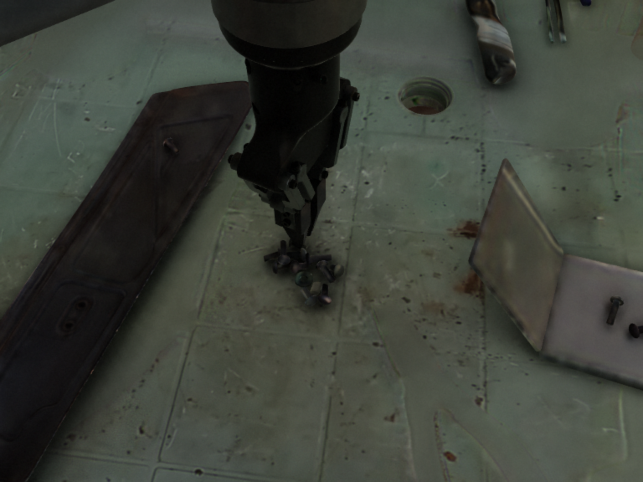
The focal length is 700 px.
Prompt: If you measured from the camera, would the screwdriver at pixel (498,38) or the long metal plate at pixel (156,206) be closer?
Response: Looks like the long metal plate.

Prompt: Point (50,125): more than 16 inches from the lens or not? Yes or no?
Response: yes

Prompt: What depth would a depth sensor at the camera report for point (214,120)? Round it.
Response: 23 inches from the camera.

Prompt: Estimate depth: the bent metal panel at pixel (554,286). Round it.
Response: It's roughly 19 inches from the lens.

Prompt: Which one is deeper in the image, point (500,27) or point (231,238)?
Response: Point (500,27) is farther.

Prompt: Distance of point (159,160) from the lens? Round it.
Response: Roughly 22 inches from the viewpoint.

